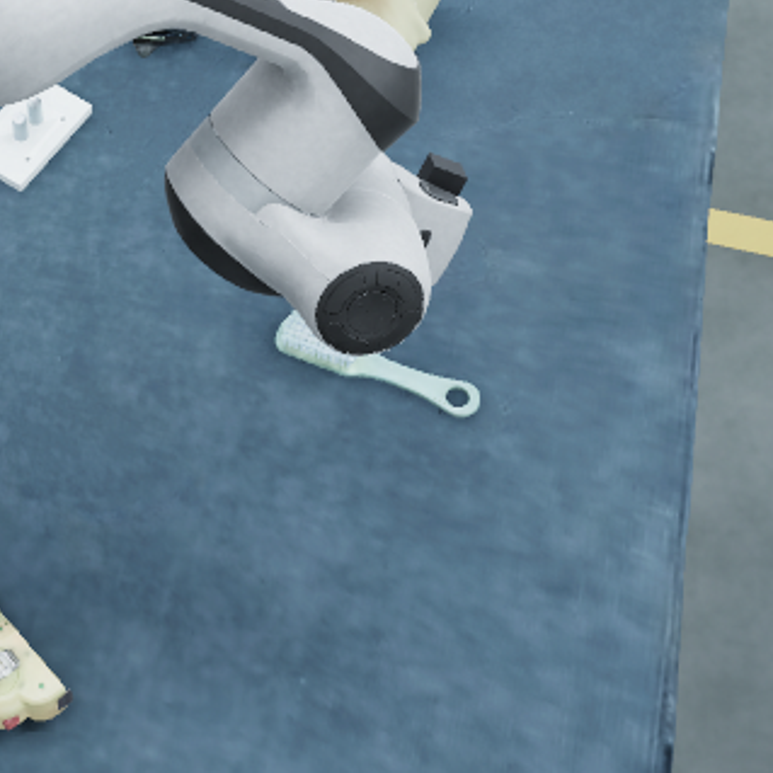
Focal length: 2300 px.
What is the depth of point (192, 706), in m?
1.649
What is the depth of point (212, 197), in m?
1.412
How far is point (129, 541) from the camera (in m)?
1.721
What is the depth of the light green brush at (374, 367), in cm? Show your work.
Real size ≈ 16.3 cm
Edge pixels: (279, 327), (474, 409)
Size in the image = √((474 - 279)² + (409 - 327)²) = 212 px
Distance = focal length × real size / size in the image = 2300 × 16.3 / 212 = 176.8 cm
